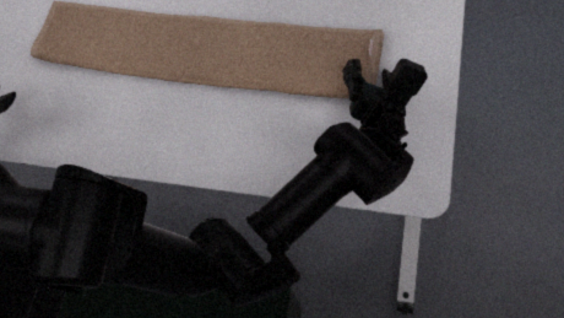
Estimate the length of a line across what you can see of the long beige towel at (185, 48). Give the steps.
Real span ≈ 78.2 cm
Edges: (38, 35), (378, 65)
Span in the image = √((378 − 38)² + (65 − 35)²) = 341 px
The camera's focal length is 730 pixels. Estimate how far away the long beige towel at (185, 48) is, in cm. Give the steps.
Depth = focal length × real span / span in the image = 730 × 78.2 / 341 = 167.4 cm
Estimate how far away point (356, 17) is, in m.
1.52
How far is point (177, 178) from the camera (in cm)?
145.7
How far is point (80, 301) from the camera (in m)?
1.88
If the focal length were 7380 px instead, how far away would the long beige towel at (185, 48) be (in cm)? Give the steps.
Depth = focal length × real span / span in the image = 7380 × 78.2 / 341 = 1692.4 cm
